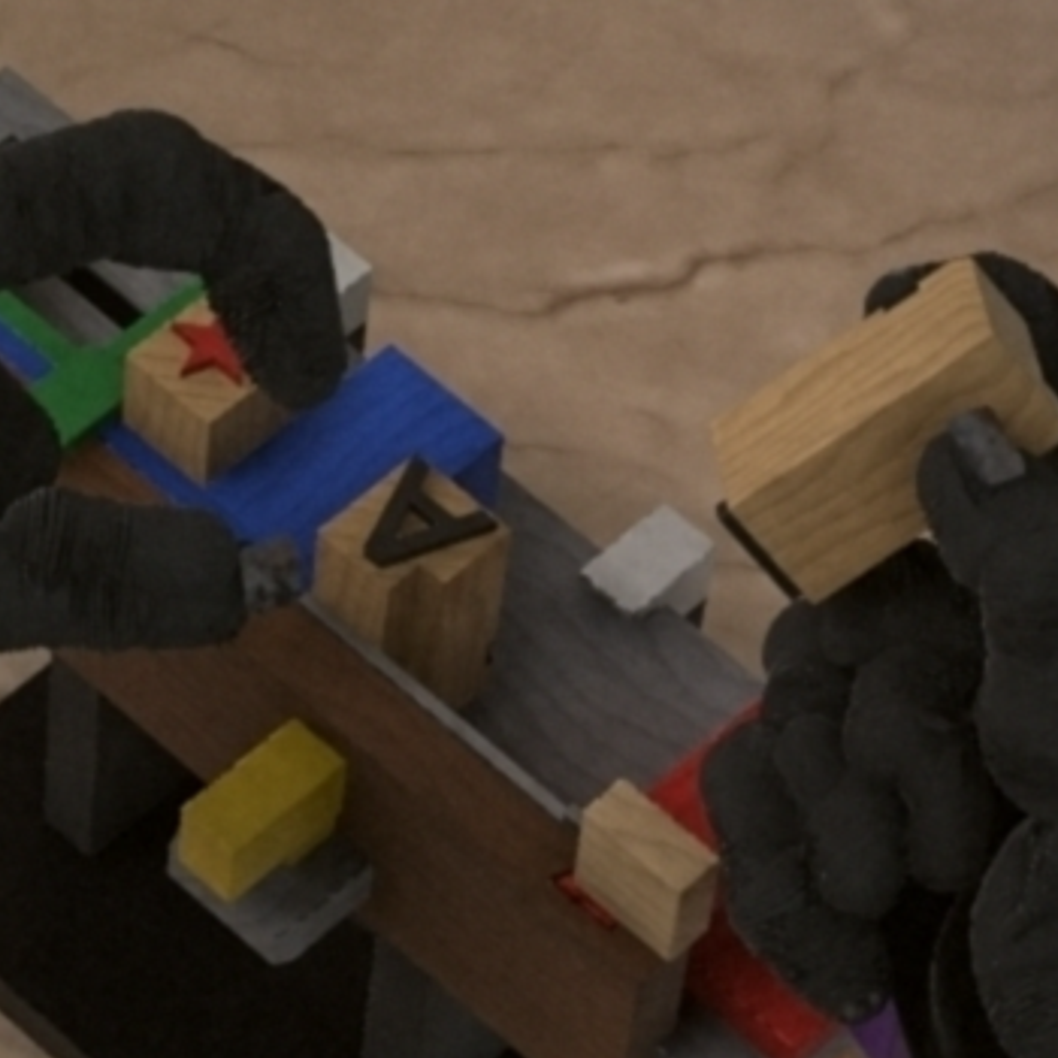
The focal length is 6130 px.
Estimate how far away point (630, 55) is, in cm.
144.0
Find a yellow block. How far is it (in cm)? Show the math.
Position in the image: (297, 805)
Endpoints: (193, 872), (338, 754)
Span in pixels = √((338 − 193)² + (872 − 754)²) = 187 px
Real span ≈ 3.4 cm
Depth = focal length × real span ÷ span in pixels = 6130 × 3.4 ÷ 187 = 111.5 cm
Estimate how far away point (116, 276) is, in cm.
120.1
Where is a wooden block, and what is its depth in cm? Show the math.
Position in the image: (445, 560)
Endpoints: (372, 643), (486, 507)
Span in pixels = √((486 − 372)² + (643 − 507)²) = 177 px
Real span ≈ 3.3 cm
Depth = focal length × real span ÷ span in pixels = 6130 × 3.3 ÷ 177 = 114.3 cm
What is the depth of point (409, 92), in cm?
142.7
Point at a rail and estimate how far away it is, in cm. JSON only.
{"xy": [482, 869], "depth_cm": 109.7}
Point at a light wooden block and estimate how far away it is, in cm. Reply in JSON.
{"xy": [639, 856], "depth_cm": 106.6}
